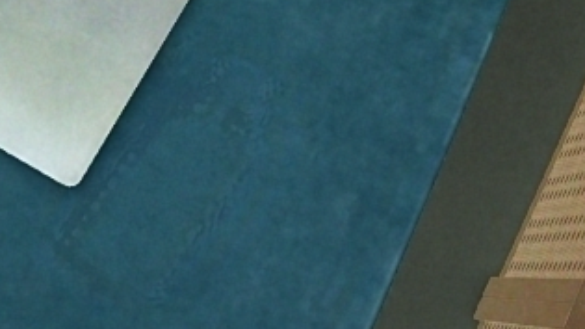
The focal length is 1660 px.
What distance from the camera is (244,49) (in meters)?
1.460

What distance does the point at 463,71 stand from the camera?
4.883 feet

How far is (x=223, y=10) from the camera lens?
1.460m

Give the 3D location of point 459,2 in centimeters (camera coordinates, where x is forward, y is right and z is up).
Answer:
(149.3, 15.1, 14.6)

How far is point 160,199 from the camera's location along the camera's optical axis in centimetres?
143.9

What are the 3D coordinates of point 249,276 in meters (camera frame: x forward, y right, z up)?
(1.446, -0.037, -0.096)

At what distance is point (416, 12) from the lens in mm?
1486

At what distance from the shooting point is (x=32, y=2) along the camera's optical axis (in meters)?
1.420

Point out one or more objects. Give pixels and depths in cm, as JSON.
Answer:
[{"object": "silver laptop", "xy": [47, 84], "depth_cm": 141.7}]

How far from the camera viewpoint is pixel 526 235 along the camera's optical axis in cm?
218.6

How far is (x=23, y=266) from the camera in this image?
1418mm
